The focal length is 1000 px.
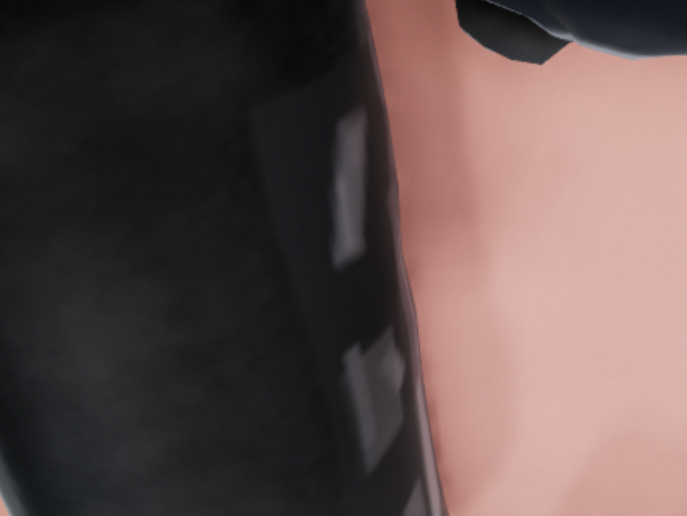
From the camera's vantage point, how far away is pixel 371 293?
157 mm

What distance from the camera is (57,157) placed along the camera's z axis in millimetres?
126

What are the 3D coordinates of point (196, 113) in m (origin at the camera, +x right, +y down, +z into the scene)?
(-0.019, -0.018, 0.127)

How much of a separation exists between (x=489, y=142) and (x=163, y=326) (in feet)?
0.243

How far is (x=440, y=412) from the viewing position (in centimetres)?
20.6

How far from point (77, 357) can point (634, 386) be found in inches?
4.57

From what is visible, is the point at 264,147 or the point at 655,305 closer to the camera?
the point at 264,147

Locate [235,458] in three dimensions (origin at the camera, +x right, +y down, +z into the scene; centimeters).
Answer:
(-1.6, 2.9, 14.7)

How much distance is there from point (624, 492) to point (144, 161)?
0.446 feet

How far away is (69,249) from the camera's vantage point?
13.0 centimetres

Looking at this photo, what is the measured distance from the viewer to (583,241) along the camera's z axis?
189 millimetres

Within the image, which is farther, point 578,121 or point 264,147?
point 578,121

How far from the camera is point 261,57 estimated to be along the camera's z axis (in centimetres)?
12.9

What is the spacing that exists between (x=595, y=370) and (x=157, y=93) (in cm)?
11.4

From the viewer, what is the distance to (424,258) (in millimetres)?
191

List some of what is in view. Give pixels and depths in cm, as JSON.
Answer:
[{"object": "black rounded cylinder", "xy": [4, 26], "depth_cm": 12.1}]

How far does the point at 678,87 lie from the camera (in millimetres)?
176
